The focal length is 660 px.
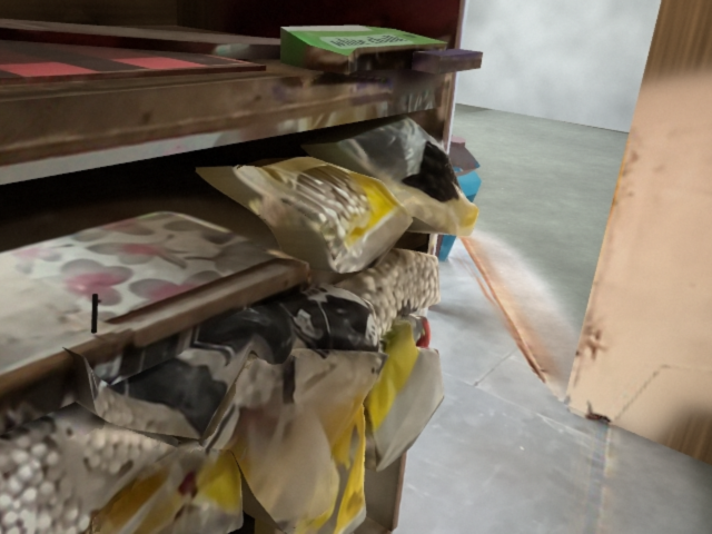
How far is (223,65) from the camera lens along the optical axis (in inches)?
17.13

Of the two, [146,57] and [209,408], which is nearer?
[209,408]

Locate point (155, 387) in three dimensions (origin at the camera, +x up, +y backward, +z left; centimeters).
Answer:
(-7.6, -40.7, 12.6)

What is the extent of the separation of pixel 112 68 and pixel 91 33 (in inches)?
5.12

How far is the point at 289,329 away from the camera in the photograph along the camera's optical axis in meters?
0.462

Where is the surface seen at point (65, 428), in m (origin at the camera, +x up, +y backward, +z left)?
(-0.090, -0.359, 0.162)

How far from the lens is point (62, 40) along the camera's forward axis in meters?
0.486

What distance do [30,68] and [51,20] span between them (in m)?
0.372

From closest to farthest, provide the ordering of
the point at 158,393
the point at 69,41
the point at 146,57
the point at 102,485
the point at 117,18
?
the point at 102,485, the point at 158,393, the point at 146,57, the point at 69,41, the point at 117,18

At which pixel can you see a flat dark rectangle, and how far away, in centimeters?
[260,48], 50.5 centimeters

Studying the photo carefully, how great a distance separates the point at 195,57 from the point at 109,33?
88 mm

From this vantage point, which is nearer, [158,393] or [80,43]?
[158,393]

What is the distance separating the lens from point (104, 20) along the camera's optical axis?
721mm

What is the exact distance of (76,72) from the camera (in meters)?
0.359

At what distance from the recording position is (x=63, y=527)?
0.357 metres

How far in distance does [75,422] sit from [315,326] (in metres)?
0.181

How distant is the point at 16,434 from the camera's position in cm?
34.4

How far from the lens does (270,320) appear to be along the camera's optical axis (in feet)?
1.491
